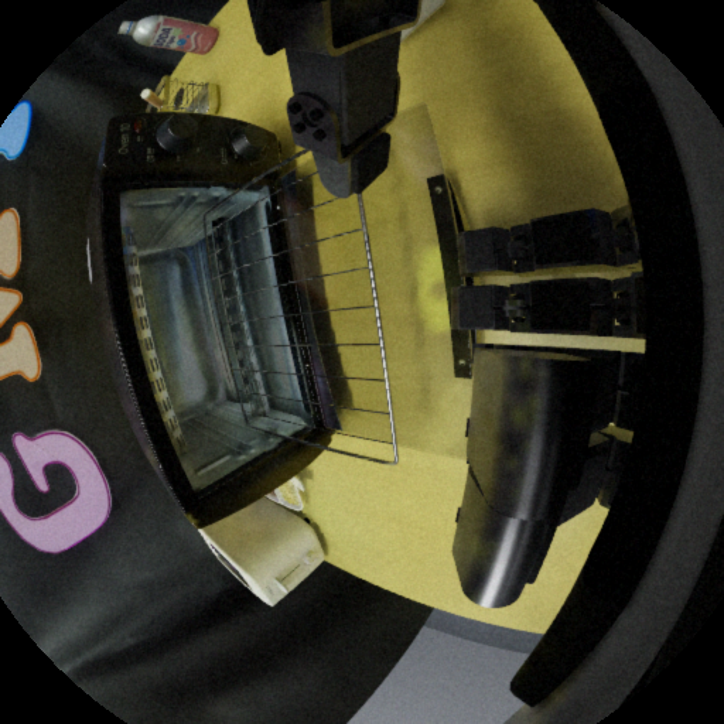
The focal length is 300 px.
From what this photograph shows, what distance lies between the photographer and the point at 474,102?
157 mm

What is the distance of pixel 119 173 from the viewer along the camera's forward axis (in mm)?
137

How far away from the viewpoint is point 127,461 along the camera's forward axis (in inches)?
21.10

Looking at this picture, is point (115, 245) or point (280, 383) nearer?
point (115, 245)

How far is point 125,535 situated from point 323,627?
22.03 inches

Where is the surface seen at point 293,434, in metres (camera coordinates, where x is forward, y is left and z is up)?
(0.314, 0.075, -0.080)

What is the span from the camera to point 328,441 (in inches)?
12.64

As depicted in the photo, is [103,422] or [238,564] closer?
[238,564]

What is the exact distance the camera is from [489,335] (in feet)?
0.727

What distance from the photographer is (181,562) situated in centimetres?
56.6

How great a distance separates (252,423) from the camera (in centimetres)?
34.1

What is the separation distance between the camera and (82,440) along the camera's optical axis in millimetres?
431

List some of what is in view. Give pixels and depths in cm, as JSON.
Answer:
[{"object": "silver wire basket", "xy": [209, 95], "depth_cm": 28.5}]

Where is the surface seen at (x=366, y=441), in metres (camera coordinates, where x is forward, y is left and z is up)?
(0.341, -0.006, -0.094)

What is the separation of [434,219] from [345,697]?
871 millimetres

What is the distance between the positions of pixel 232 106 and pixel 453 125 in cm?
34.8

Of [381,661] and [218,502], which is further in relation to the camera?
[381,661]

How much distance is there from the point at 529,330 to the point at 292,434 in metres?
0.257
